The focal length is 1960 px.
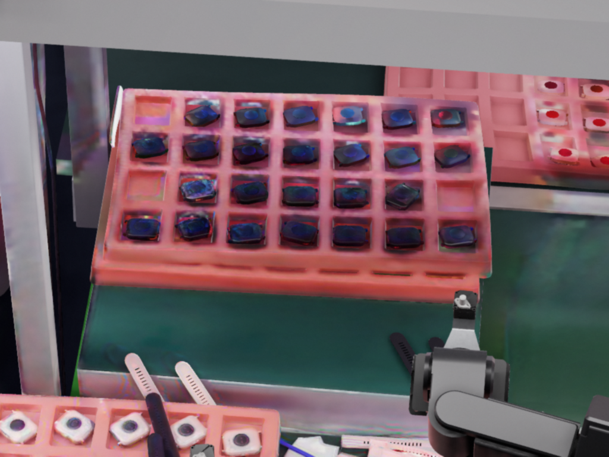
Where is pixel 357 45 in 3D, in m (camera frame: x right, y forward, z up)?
(0.048, 1.781, 0.166)

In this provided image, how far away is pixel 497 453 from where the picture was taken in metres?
2.044

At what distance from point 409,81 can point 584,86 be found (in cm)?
27.8

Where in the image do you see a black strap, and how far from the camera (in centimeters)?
(154,438), 242.2 centimeters

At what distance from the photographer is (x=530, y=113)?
3.017 metres

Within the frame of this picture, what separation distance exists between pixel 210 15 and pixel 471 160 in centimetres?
104.7

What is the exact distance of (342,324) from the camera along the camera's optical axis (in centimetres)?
257.7

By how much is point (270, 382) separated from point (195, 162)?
40.1cm

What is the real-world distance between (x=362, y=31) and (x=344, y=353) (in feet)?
2.747

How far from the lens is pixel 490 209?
2.894 meters

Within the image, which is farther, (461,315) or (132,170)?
(132,170)

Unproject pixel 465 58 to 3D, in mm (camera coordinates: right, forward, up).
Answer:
(146, 1785, 155)

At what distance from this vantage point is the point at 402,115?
2.820 metres

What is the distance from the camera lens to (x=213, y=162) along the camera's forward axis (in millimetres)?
2749

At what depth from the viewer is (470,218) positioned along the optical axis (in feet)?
8.731

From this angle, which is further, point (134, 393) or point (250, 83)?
point (250, 83)

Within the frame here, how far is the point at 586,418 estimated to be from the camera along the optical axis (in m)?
2.009

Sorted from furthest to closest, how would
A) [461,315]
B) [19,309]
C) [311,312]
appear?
[311,312] → [19,309] → [461,315]
